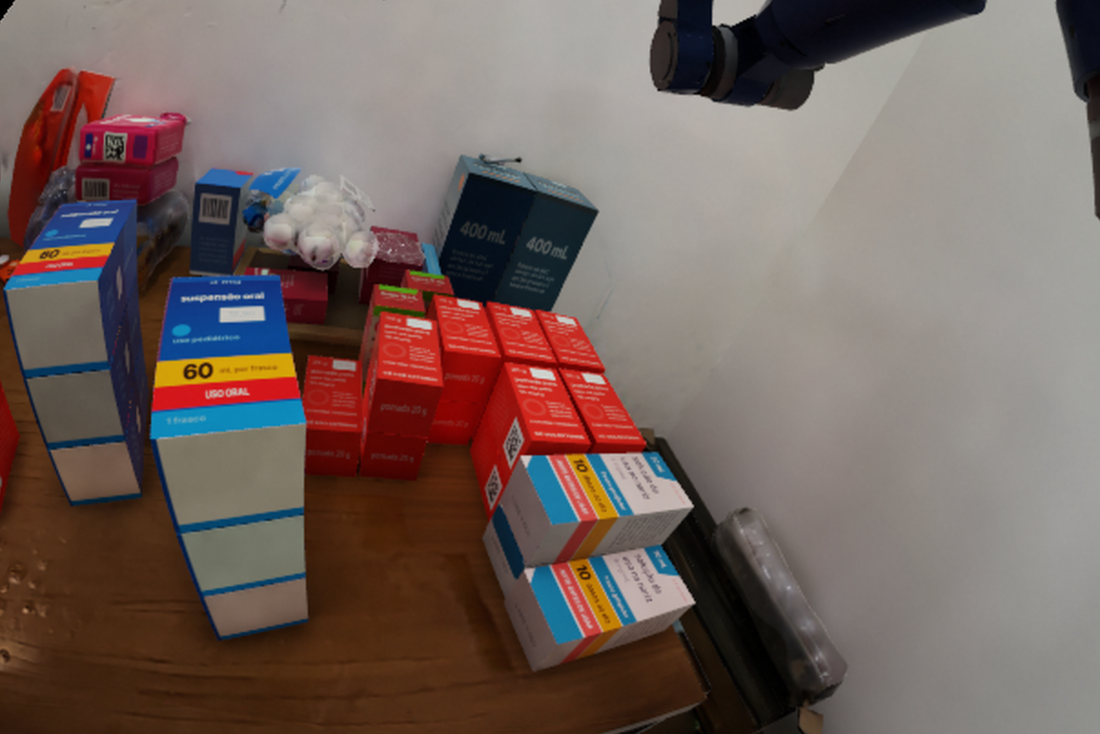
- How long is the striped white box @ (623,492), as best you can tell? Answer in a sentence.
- From one end to the other, the striped white box @ (623,492) is roughly 4.6 inches.
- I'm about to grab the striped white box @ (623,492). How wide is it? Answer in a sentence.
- The physical width of the striped white box @ (623,492) comes out to 2.5 inches.
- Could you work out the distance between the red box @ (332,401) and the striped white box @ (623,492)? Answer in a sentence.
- distance from the red box @ (332,401) to the striped white box @ (623,492) is roughly 8.0 inches
